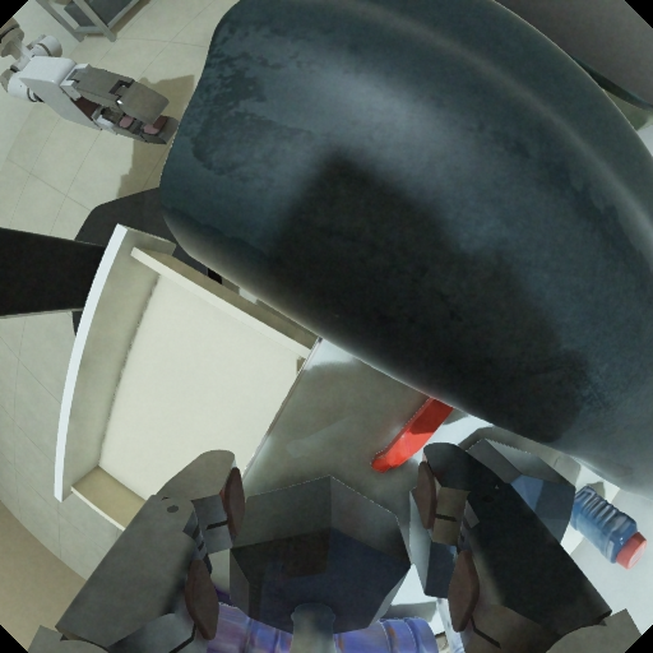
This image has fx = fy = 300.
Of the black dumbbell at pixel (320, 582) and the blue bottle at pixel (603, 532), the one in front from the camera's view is the black dumbbell.
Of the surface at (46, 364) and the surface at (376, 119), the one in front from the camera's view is the surface at (376, 119).
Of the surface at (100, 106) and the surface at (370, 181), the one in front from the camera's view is the surface at (370, 181).
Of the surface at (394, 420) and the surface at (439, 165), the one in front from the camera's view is the surface at (439, 165).
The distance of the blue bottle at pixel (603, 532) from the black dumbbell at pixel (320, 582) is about 325 millimeters.
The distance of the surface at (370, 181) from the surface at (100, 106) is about 477 millimeters.
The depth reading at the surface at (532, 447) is 245 millimeters.
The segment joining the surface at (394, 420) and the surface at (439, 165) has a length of 201 millimeters.
